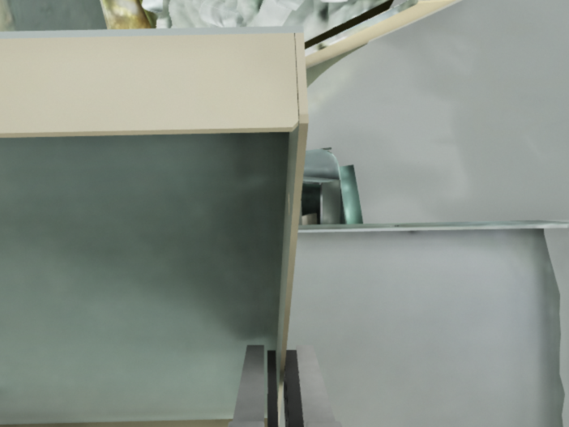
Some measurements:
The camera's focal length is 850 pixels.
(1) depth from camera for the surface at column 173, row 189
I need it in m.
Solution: 0.134
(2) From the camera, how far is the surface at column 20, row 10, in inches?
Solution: 20.6
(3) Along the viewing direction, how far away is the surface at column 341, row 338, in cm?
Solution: 35.5
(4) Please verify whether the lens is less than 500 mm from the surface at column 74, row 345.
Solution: yes
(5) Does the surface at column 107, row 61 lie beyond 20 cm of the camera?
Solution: no
